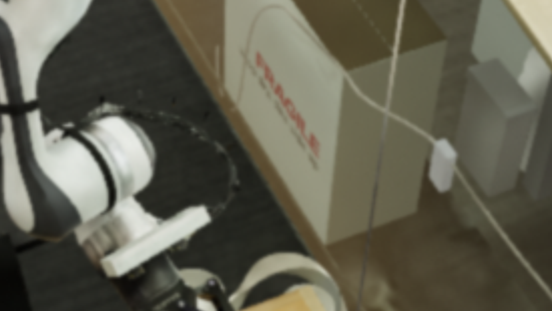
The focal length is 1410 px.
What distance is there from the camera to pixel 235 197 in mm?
3100

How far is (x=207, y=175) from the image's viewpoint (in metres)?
3.139

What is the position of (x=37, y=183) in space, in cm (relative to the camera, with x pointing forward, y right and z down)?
(154.8, -26.2, 3.1)

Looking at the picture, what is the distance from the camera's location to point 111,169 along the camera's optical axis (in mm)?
1596

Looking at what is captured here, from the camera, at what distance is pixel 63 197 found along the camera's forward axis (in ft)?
5.113

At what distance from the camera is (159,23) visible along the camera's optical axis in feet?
11.335

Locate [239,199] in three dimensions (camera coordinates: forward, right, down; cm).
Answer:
(309.7, -7.9, 9.7)

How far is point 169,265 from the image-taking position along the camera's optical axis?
168.3 cm

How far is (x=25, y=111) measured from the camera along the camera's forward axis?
153.1 centimetres

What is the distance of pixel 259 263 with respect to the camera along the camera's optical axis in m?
2.874

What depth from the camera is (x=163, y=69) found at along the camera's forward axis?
335.2 cm
